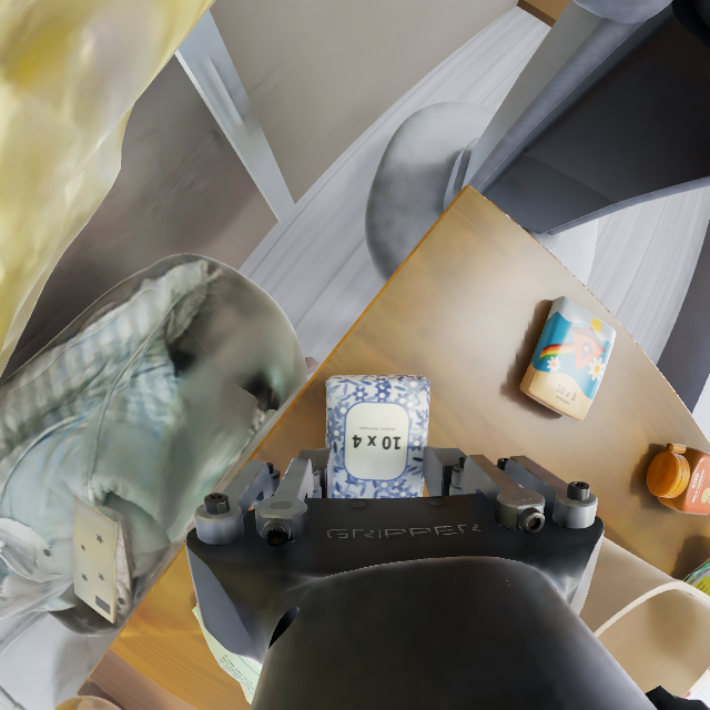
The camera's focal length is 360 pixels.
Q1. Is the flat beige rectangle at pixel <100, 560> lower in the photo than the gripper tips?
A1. Yes.

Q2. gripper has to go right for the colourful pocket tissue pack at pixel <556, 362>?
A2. Yes.

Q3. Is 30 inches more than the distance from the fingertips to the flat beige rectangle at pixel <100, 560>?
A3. Yes.

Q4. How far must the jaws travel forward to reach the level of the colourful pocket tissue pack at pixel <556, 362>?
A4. 1.8 centimetres or so.

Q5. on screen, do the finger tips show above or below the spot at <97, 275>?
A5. In the camera image, the finger tips are below the spot at <97, 275>.

